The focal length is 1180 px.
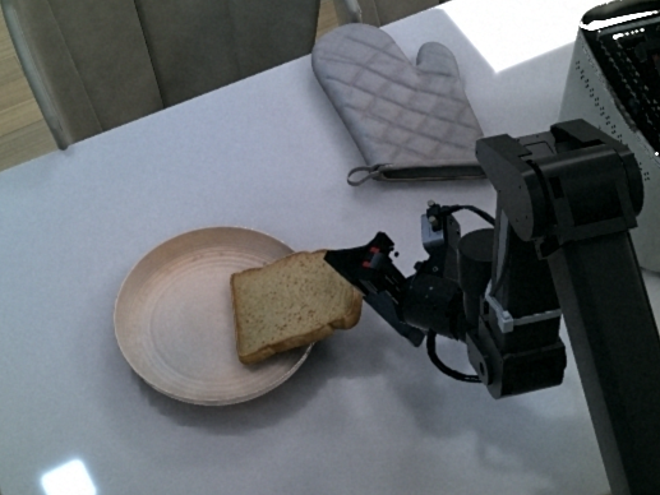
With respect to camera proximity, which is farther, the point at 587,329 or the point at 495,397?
the point at 495,397

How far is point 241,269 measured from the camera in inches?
52.93

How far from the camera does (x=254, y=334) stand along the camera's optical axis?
4.148 ft

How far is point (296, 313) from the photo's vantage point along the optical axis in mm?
1260

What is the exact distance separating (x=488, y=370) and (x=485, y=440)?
0.634 feet

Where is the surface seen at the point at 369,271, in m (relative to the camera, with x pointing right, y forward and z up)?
(0.038, 1.134, -0.023)

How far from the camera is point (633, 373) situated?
82.3 centimetres

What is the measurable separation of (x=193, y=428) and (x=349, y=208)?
0.336 meters

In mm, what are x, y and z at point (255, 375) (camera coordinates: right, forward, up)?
(-79, 1262, -138)

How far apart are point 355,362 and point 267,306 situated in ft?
0.374

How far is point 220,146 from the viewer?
1.473 meters

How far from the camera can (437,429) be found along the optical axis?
48.69 inches

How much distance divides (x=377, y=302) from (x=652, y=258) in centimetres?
31.9

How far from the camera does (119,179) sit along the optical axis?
4.737ft

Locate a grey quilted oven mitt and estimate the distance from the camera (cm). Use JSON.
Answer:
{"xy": [351, 59], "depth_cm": 151.2}

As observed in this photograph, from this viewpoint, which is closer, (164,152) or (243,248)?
(243,248)

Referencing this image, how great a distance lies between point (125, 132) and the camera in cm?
148.9

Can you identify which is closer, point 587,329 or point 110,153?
point 587,329
